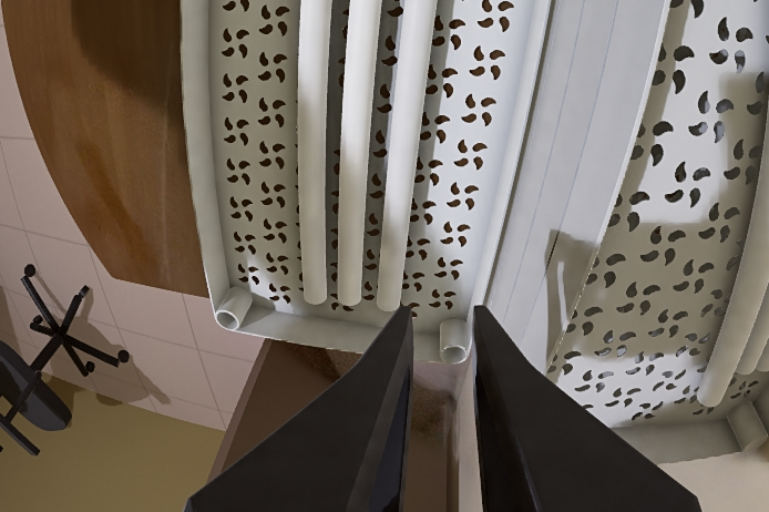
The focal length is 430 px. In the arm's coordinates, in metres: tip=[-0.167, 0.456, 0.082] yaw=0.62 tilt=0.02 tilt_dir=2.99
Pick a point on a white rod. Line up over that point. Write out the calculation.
White rod: pixel (764, 238)
Going straight down, the gripper lands at: (444, 126)
Gap right in the image ~ 0.141 m
Gap up in the image ~ -0.007 m
Image right, in the arm's axes = (cos(yaw), sin(yaw)) = (cos(0.62), sin(0.62)) = (0.814, 0.581)
Image up, in the arm's axes = (-sin(yaw), cos(yaw)) = (-0.581, 0.814)
Move = gap right * image right + gap up * image up = 0.141 * (0.814, 0.581) + (-0.007) * (-0.581, 0.814) = (0.119, 0.076) m
Target = tip + move = (-0.167, 0.456) + (0.119, 0.076) = (-0.048, 0.532) m
Distance to move = sqrt(0.119**2 + 0.076**2) = 0.141 m
Already lined up (within 0.02 m)? 0.141 >= 0.02, so no
